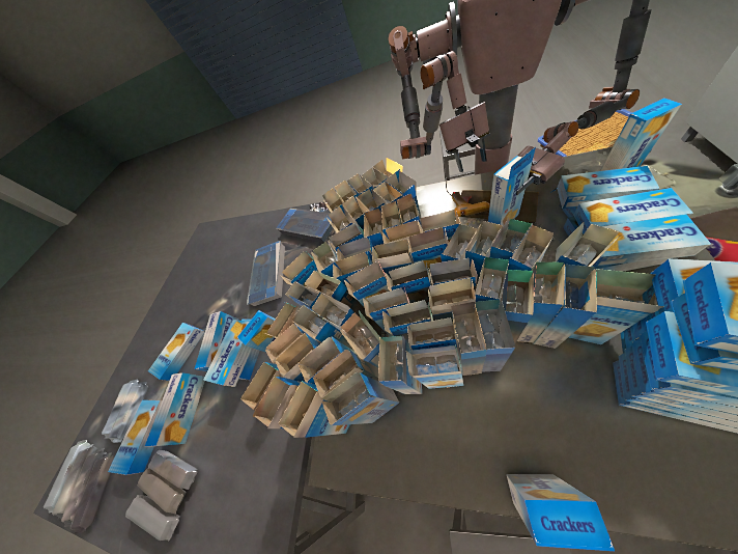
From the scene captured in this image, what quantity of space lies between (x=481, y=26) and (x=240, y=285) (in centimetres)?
152.0

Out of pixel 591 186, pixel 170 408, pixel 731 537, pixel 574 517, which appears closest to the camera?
pixel 574 517

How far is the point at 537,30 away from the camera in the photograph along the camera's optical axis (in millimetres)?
789

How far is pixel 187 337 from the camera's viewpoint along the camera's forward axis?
1199mm

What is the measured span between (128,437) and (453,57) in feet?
5.881

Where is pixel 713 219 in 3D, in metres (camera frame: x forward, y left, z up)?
(0.897, -1.397, 0.233)

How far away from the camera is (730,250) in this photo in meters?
0.830

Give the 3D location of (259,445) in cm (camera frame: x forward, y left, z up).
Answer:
(88.2, 38.5, -60.1)

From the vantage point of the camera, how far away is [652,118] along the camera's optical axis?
2.312 feet

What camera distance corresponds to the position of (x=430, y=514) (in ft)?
3.989

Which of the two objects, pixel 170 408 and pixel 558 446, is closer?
pixel 558 446

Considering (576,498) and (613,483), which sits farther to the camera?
(613,483)

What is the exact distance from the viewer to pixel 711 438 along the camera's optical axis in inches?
20.53

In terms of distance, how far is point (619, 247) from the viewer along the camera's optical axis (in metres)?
0.677

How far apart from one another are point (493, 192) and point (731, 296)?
0.618 m

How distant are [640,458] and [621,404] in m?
0.114

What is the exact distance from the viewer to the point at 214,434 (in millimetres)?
965
